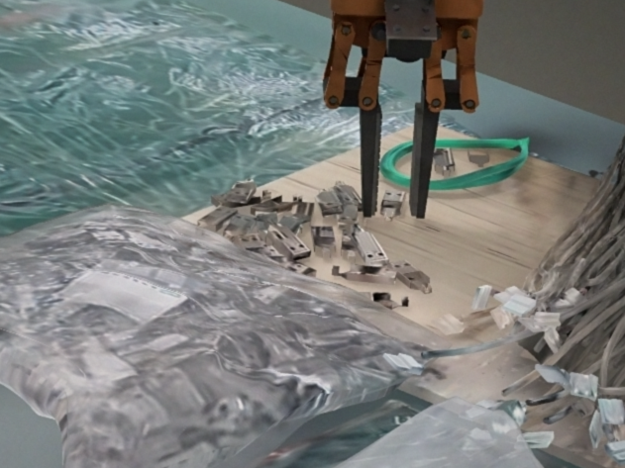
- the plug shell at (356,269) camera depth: 1.33 m
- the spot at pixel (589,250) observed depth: 1.36 m
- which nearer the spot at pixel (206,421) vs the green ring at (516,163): the spot at pixel (206,421)
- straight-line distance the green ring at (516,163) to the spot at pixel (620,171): 0.06 m
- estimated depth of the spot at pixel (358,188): 1.44 m
